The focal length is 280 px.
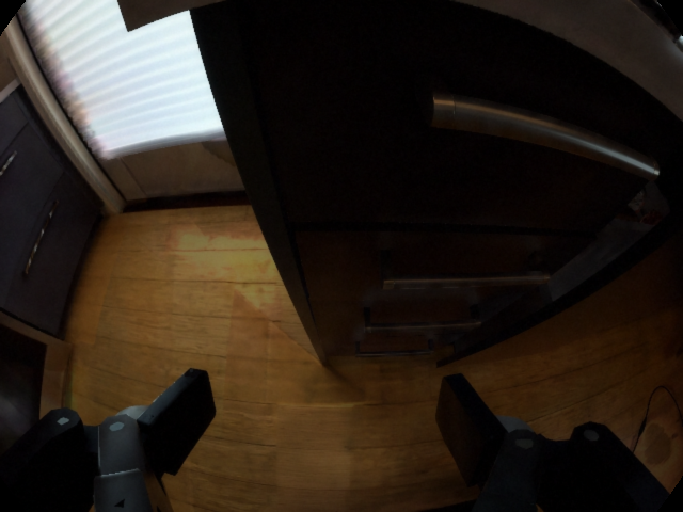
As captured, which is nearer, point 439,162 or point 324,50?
point 324,50

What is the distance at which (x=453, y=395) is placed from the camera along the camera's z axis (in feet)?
0.255

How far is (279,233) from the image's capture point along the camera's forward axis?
0.703 ft

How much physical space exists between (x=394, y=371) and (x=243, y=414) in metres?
0.494

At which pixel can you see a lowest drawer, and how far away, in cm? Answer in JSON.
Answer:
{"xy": [435, 342], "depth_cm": 61.6}

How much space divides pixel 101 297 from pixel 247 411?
0.837 meters

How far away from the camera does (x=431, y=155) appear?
0.148m

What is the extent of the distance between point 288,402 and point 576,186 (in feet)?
2.825

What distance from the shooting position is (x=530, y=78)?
3.76 inches

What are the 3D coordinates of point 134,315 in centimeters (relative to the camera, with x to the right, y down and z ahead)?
(-81.7, 23.4, 88.1)

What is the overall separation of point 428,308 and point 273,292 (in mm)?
667

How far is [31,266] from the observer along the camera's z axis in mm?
597

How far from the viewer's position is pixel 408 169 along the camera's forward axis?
15.8cm

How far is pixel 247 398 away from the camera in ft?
2.515

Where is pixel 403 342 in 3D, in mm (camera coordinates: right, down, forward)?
(140, 195, 597)

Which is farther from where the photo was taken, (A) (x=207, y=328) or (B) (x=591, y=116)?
(A) (x=207, y=328)

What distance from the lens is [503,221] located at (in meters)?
0.201

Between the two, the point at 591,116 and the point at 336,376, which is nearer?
the point at 591,116
